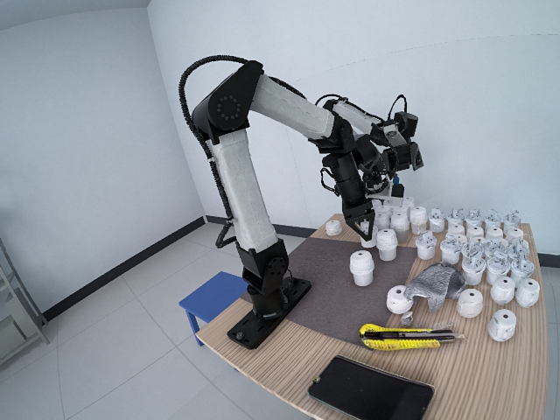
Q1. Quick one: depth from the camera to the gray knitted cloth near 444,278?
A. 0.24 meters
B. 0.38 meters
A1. B.

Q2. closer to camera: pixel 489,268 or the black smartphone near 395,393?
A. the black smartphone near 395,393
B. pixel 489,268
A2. A.

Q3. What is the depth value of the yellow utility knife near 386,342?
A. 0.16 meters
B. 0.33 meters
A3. B.

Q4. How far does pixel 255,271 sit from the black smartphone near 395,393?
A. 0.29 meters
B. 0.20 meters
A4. A.

